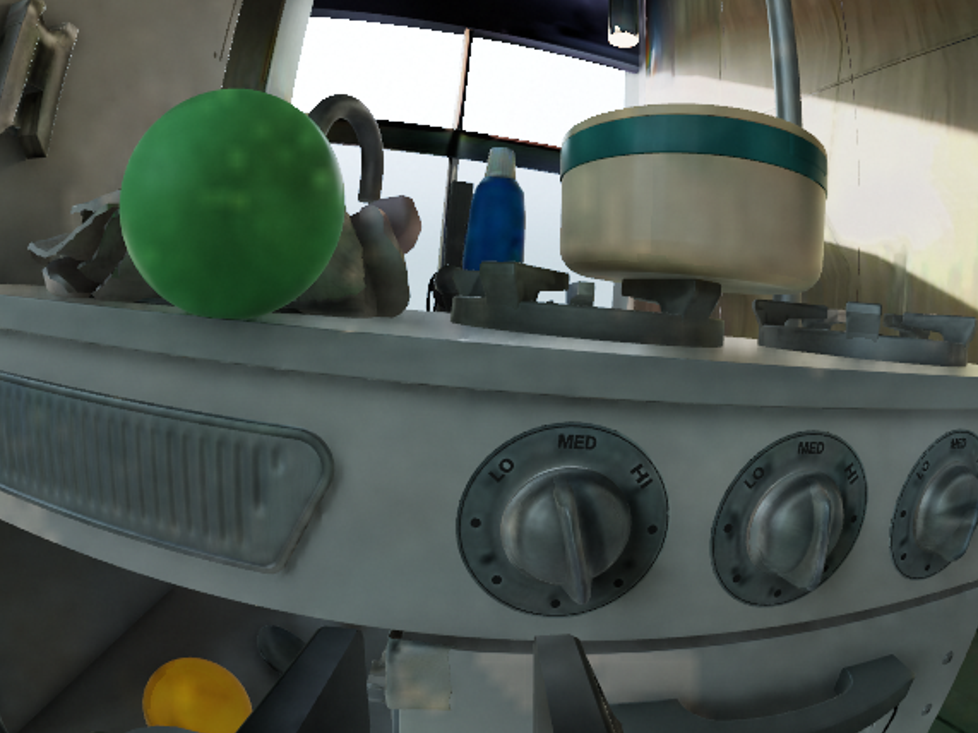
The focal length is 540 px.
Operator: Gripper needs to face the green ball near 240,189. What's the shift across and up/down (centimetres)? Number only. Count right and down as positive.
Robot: -5.0, -8.8
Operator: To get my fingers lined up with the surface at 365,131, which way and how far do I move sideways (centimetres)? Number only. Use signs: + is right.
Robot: -9.7
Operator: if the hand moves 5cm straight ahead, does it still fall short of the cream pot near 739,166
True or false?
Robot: true
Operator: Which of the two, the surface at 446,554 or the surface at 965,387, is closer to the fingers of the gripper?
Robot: surface at 446,554
